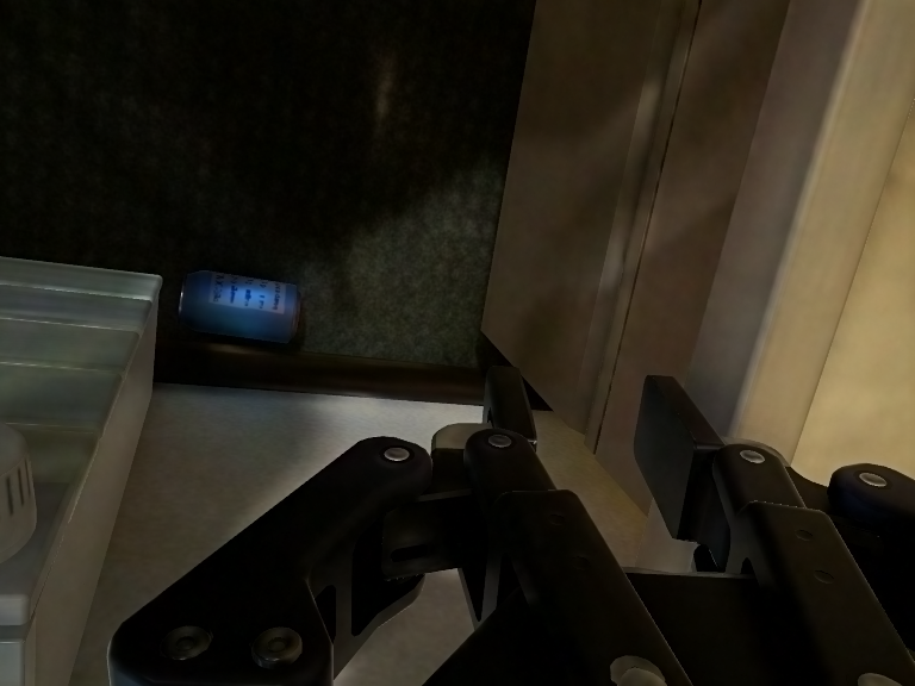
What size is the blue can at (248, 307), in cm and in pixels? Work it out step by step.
True size ~ 12.1 cm
Opposite edges: (179, 297), (298, 315)
Size in the image = sqrt((298 - 179)**2 + (315 - 297)**2) = 120 px
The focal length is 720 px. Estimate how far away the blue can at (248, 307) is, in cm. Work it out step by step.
Distance from the camera = focal length * true size / size in the image = 720 * 12.1 / 120 = 72.6 cm
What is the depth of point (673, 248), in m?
0.46
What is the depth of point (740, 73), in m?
0.40
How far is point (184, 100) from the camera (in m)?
0.73
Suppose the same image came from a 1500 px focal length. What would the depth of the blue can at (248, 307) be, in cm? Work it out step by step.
Distance from the camera = focal length * true size / size in the image = 1500 * 12.1 / 120 = 151.2 cm
